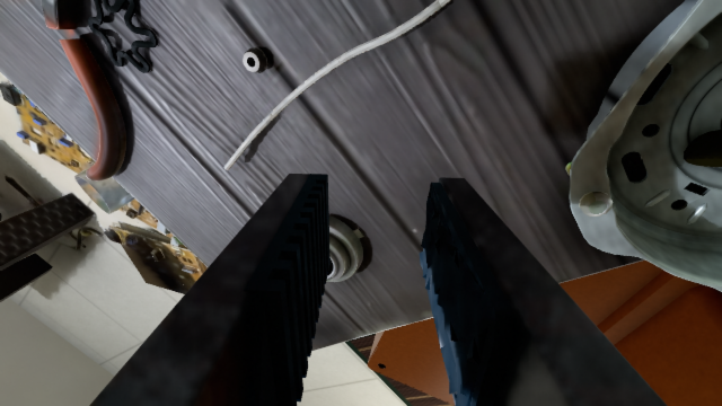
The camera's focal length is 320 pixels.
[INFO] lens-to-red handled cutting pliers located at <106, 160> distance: 167 mm
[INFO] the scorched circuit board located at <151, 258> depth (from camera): 933 mm
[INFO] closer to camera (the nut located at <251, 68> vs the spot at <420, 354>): The nut located at <251, 68>
